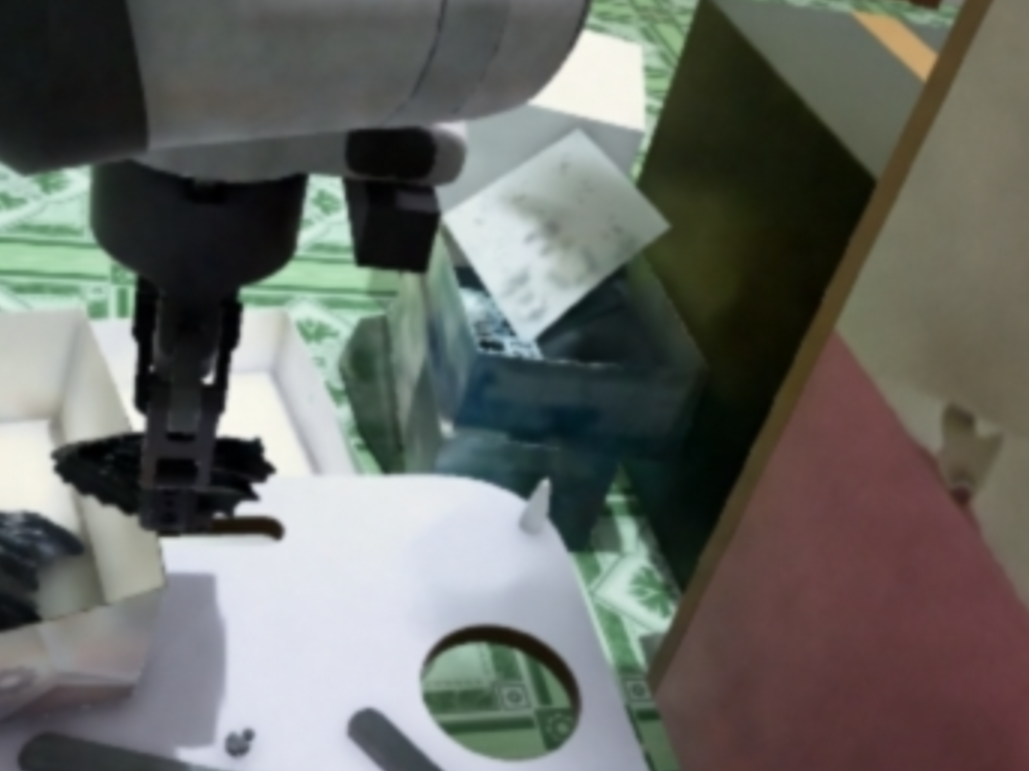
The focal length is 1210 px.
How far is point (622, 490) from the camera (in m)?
1.150
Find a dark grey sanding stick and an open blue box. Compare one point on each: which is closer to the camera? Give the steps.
Dark grey sanding stick: pixel (382, 739), depth: about 55.3 cm
Open blue box: pixel (556, 259), depth: about 104.6 cm
Depths: 55.3 < 104.6
Closer: dark grey sanding stick
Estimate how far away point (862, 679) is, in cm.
70.3
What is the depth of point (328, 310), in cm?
126.5
